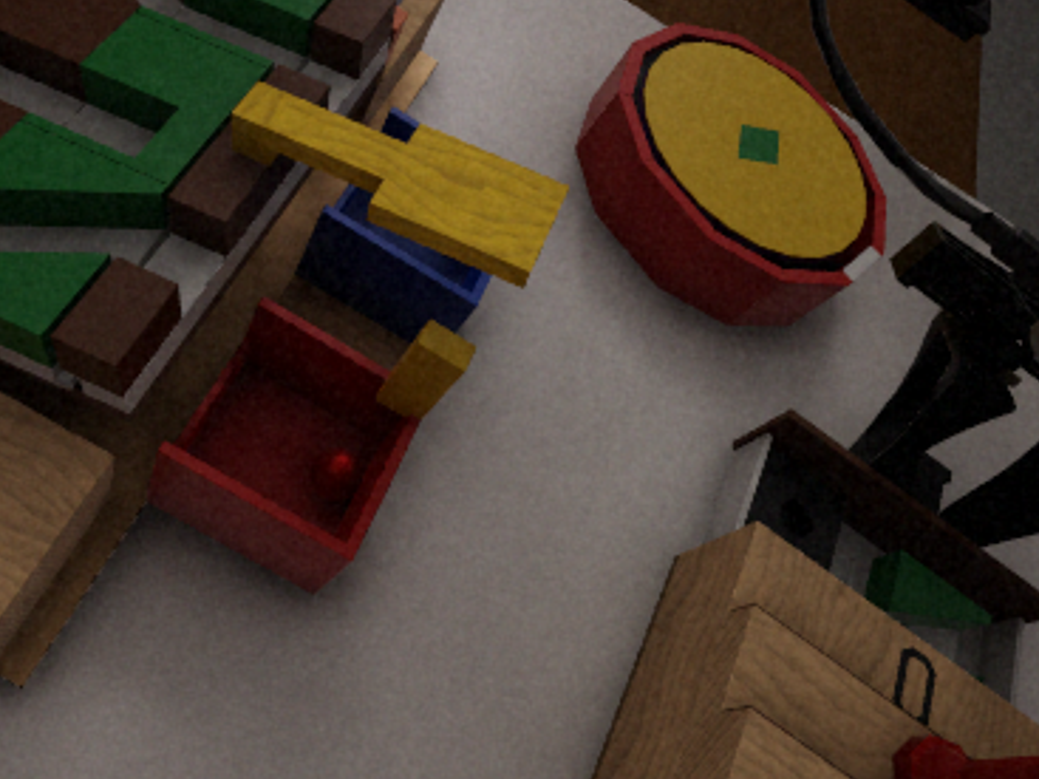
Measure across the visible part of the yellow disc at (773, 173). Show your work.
Actual span: about 12.4 cm
Endpoints: (659, 59), (846, 246)
Span in the image = sqrt((846 - 659)^2 + (246 - 59)^2) = 264 px
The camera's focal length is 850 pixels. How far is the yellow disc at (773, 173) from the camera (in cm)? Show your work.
Depth = focal length * actual span / span in the image = 850 * 12.4 / 264 = 39.9 cm
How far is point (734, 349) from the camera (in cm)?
39.7
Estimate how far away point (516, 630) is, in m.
0.301
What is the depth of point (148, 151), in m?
0.236
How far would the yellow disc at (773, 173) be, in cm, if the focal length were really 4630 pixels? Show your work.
Depth = focal length * actual span / span in the image = 4630 * 12.4 / 264 = 217.5 cm
